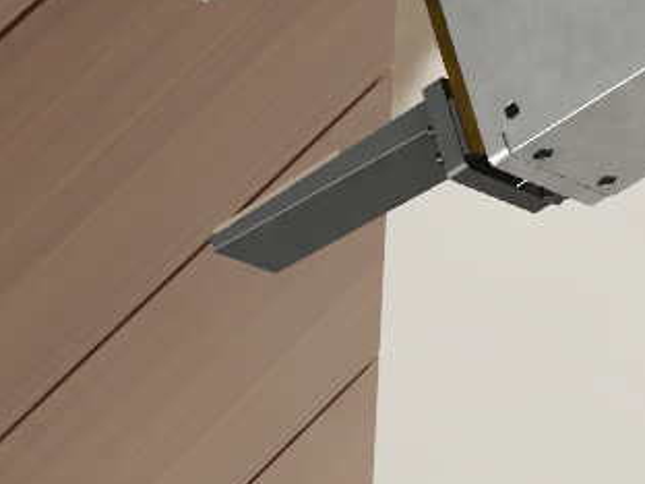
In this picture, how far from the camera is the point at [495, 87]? 0.86 metres or so.
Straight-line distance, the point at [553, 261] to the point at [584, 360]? My estimate is 0.06 metres.
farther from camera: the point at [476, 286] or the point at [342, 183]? The point at [476, 286], it's more distant.
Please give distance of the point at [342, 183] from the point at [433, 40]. Looks like 1.09 metres.
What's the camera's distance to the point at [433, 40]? About 1.99 metres.
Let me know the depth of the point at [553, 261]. The point at [553, 261] sits about 1.92 metres away.
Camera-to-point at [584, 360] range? It's about 1.89 metres away.
